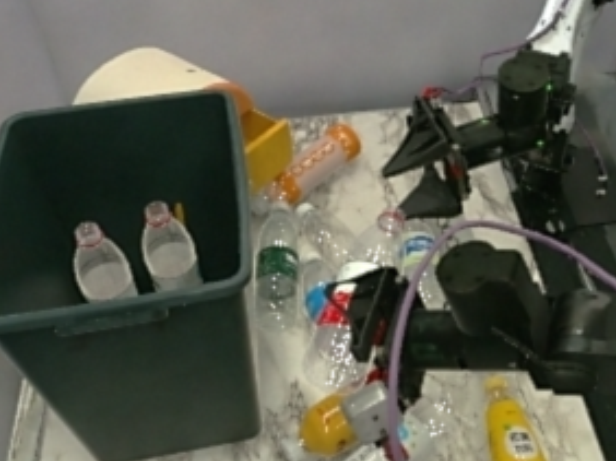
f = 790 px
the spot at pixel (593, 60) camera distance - 149.6 cm.
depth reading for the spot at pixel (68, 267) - 108.5 cm.
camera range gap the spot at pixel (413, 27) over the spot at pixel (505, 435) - 46.5 cm.
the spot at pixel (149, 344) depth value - 83.8 cm.
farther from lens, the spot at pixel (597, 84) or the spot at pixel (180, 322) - The spot at pixel (597, 84).
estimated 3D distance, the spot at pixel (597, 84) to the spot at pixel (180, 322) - 102.0 cm.
